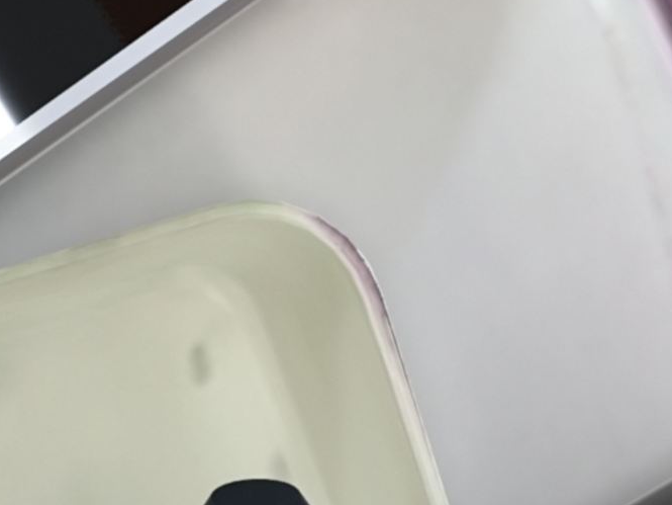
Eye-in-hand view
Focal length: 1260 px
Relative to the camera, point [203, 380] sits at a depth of 14.9 centimetres.
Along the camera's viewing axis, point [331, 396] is 13.2 centimetres out.
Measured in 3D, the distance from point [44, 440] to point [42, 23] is 4.7 centimetres.
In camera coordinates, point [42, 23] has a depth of 13.9 centimetres.
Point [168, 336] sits 14.9 centimetres from the camera.
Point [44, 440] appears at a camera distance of 14.5 centimetres.
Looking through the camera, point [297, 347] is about 13.7 centimetres away.
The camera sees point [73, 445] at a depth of 14.6 centimetres.
